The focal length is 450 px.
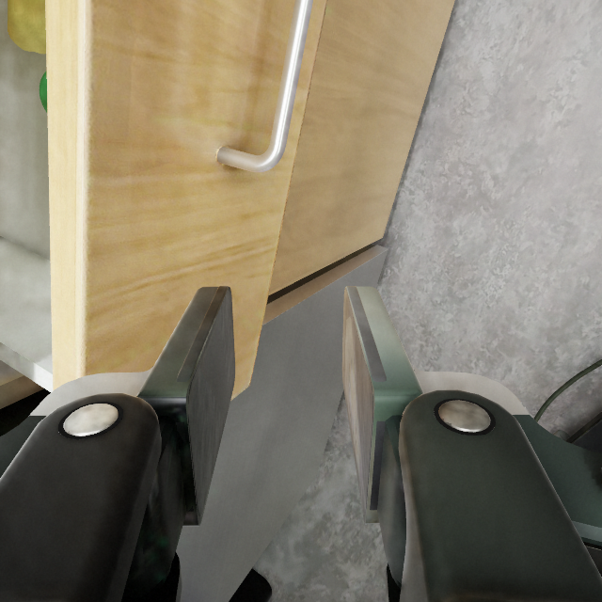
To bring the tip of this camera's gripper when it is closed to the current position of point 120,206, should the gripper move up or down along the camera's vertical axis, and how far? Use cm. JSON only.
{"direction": "up", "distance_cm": 4.2}

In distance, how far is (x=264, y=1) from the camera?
0.20 m

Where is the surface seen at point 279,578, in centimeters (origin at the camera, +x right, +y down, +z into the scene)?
(-6.7, 87.9, 142.8)

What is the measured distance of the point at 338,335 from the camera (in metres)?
0.76

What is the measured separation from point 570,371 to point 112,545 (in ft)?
3.28

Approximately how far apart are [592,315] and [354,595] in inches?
40.40

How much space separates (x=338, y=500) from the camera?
122.9cm

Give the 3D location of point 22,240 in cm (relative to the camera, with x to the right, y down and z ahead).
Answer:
(-23.6, -5.1, 38.0)

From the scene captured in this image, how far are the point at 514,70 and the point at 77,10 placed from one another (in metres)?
0.84

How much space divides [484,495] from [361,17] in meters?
0.52

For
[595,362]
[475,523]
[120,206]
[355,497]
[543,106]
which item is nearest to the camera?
[475,523]

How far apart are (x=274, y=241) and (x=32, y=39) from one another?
0.616 feet

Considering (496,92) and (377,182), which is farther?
(496,92)

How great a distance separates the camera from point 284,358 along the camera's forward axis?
563 millimetres

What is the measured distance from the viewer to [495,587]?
28 millimetres

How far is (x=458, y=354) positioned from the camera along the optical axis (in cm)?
96.1

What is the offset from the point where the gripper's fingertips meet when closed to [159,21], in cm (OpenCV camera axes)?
(-4.6, -10.2, 6.3)

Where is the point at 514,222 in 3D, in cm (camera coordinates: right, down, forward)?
(39.9, -14.7, 84.3)

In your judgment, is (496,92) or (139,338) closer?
(139,338)

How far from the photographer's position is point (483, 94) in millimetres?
808

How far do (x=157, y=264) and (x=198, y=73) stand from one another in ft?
0.26

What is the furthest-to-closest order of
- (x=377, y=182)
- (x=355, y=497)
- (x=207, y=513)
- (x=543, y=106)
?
(x=355, y=497), (x=543, y=106), (x=377, y=182), (x=207, y=513)

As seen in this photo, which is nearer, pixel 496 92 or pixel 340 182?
pixel 340 182

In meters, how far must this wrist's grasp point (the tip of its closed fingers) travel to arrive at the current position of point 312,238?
0.47

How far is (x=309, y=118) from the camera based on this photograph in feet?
1.43

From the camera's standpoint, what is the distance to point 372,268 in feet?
2.60

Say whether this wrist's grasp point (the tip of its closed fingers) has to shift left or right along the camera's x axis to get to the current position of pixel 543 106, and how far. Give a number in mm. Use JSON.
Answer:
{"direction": "right", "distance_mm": 418}
